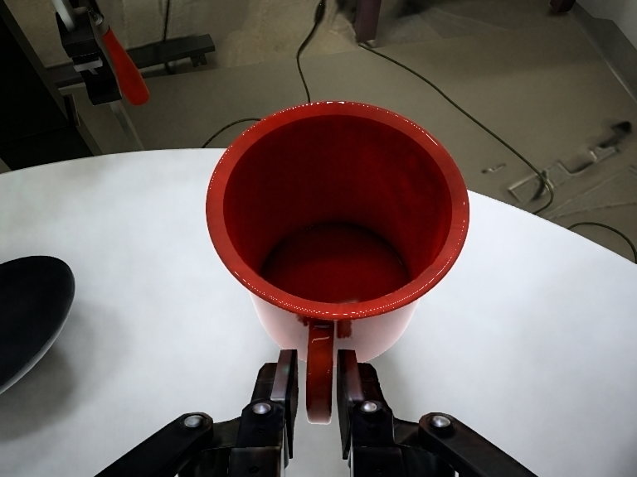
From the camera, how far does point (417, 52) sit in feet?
4.810

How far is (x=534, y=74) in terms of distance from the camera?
1.433 meters

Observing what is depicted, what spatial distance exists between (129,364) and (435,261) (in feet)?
0.619

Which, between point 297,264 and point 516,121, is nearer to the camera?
point 297,264

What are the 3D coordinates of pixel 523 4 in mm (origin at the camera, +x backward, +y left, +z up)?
(-1599, -705, 805)

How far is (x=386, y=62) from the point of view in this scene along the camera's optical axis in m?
1.440

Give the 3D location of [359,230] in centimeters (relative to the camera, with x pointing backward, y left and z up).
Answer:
(-24.8, -2.2, 0.4)

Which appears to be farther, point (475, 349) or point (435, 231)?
point (475, 349)

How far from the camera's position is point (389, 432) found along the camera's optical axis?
0.416ft

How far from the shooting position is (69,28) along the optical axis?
27.7 centimetres

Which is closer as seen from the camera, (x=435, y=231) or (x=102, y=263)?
(x=435, y=231)

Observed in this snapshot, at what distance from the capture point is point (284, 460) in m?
0.137

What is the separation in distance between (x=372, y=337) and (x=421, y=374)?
0.094 meters

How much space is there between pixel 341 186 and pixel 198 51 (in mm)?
1297

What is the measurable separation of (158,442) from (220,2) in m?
1.692

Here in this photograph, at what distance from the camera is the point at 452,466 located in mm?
120

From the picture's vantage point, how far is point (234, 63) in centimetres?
142.1
